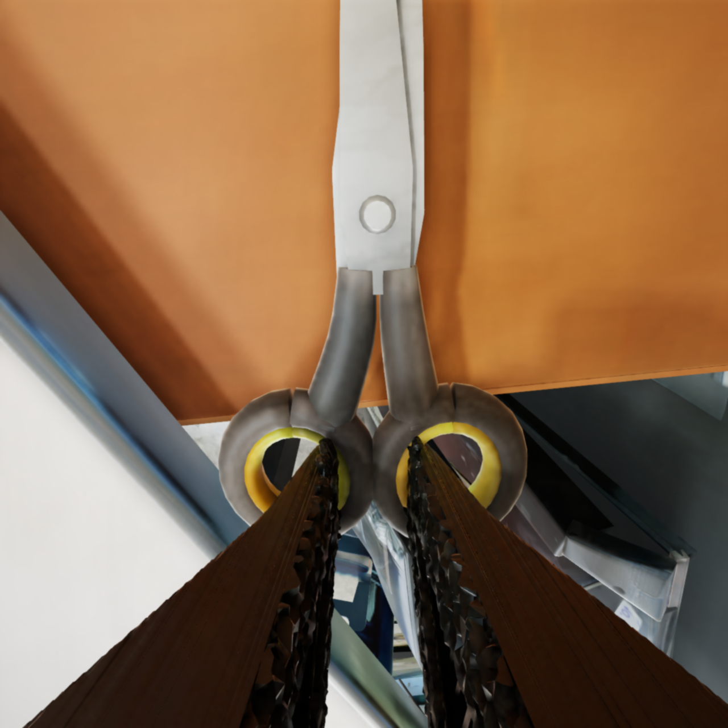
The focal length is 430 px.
measured depth of point column 176, row 449 = 100 mm
sensor-to-scissors at pixel column 381, row 77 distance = 66 mm
camera proximity point column 20, row 638 vs point column 288, row 488 = point column 288, row 488
